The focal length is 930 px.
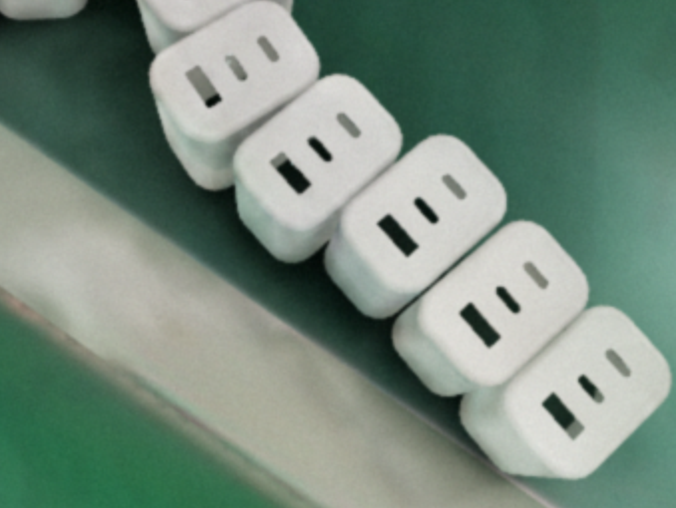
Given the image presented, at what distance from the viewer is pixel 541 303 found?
24.2 centimetres

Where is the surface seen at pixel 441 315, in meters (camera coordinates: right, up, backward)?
(0.027, -0.016, -0.239)

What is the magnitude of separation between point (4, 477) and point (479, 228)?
0.497 ft

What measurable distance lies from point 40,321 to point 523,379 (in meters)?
0.14

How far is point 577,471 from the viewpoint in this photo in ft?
0.77

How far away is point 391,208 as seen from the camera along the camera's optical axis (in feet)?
0.80

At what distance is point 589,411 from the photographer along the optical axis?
23.7 cm

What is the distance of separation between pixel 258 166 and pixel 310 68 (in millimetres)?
31

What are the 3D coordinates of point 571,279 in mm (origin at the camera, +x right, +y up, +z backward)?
(61, -7, -244)

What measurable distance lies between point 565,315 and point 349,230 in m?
0.06

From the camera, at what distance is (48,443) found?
0.897ft

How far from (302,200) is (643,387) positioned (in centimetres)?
10.0

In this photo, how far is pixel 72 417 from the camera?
0.28 meters

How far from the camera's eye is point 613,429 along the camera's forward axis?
237mm

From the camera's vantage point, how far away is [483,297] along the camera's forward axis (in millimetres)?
241

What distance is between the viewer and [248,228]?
0.29 m

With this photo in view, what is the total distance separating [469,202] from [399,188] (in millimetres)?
19

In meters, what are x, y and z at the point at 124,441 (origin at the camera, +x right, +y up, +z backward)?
(-0.062, -0.054, -0.275)
